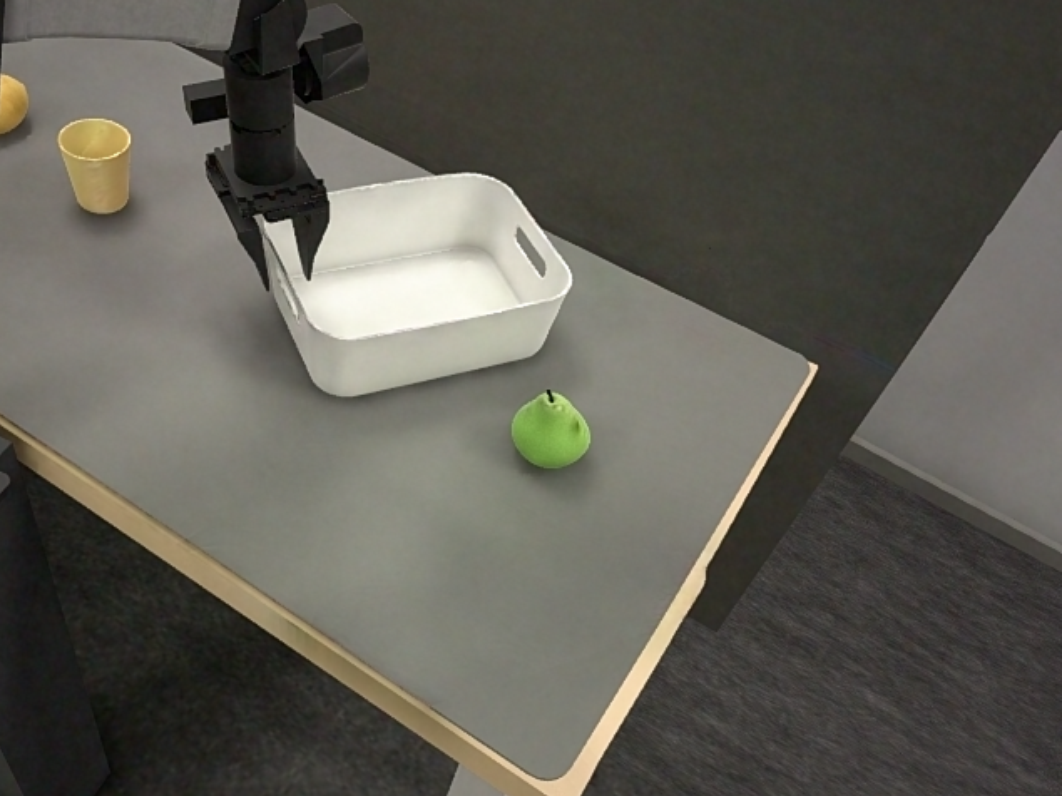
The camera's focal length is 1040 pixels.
Width of the yellow cup please. (in centimeters)
6.3

distance from camera to the yellow cup? (in centimeters)
110.4

what length is the yellow cup
(in centimeters)
9.9

From where this photo was taken, how far away is the white container? (in centimeters)
117.0

